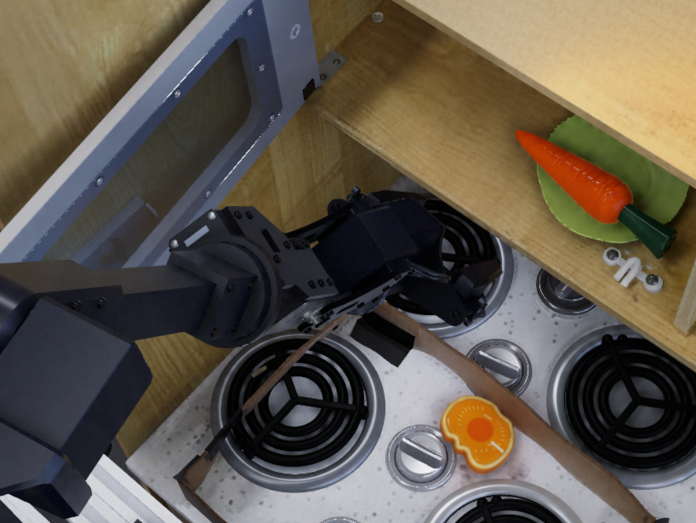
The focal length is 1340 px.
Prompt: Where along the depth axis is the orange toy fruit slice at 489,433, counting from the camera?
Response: Around 1035 millimetres.

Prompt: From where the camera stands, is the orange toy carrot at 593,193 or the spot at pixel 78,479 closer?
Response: Looks like the spot at pixel 78,479.

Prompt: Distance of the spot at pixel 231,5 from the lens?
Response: 760 millimetres from the camera.

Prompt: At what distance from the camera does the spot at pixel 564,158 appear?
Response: It's roughly 850 millimetres from the lens.

